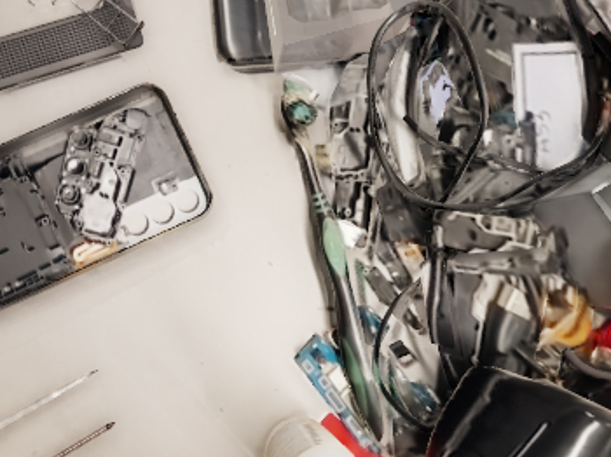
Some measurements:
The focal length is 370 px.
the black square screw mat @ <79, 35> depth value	203 mm
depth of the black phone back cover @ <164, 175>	198 mm
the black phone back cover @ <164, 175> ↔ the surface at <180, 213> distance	23 mm
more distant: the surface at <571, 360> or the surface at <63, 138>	the surface at <571, 360>
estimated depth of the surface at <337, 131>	225 mm
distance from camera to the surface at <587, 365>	221 mm
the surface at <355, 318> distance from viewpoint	196 mm
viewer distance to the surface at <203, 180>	196 mm
